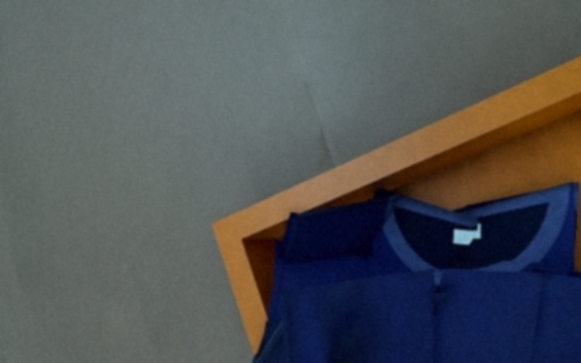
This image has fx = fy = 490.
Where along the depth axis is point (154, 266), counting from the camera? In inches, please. About 20.6 inches
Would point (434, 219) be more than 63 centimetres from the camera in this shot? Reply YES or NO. NO
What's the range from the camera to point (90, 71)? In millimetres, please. About 584 millimetres
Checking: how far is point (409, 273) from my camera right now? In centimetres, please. About 20.4 centimetres
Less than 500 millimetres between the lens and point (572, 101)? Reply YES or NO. YES
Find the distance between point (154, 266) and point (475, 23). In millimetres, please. About 389 millimetres
